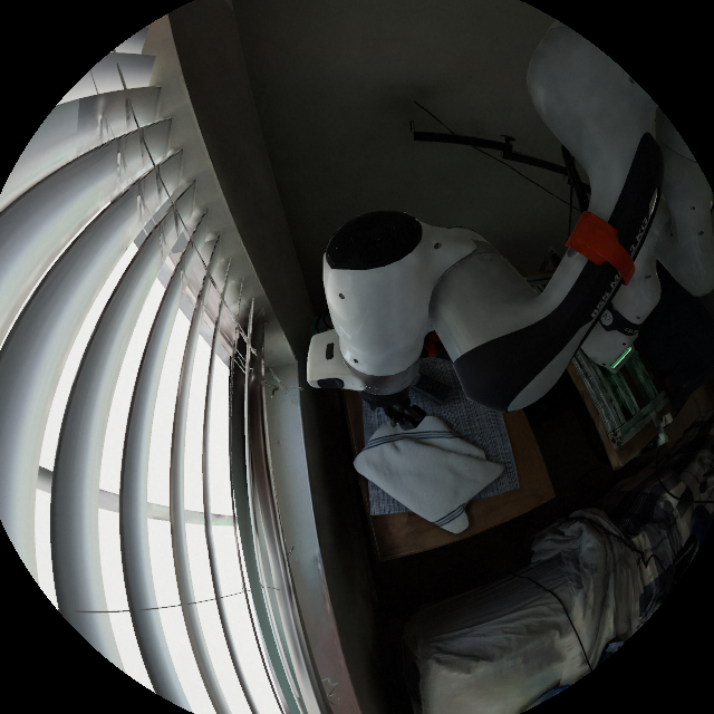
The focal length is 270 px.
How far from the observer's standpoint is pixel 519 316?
0.508 ft

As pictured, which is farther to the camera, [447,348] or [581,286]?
[447,348]

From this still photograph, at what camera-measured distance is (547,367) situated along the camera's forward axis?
0.149 meters

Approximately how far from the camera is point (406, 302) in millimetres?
183

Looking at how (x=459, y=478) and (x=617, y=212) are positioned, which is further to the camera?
(x=459, y=478)

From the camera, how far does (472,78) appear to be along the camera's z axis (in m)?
0.424

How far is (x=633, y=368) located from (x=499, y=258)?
2.253 ft

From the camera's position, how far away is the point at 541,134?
1.822 feet

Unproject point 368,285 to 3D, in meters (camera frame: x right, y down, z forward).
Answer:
(0.007, -0.046, 0.168)

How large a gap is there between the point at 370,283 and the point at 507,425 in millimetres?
553

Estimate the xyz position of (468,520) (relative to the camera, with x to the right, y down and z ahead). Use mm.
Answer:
(223, 329, 443)

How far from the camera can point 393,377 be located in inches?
10.35

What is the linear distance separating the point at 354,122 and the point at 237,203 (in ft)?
1.677

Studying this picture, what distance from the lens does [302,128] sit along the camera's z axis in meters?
0.536

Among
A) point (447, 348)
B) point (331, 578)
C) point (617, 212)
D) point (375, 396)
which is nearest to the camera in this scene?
point (617, 212)

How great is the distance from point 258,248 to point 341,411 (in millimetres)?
979

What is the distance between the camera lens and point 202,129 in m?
0.191
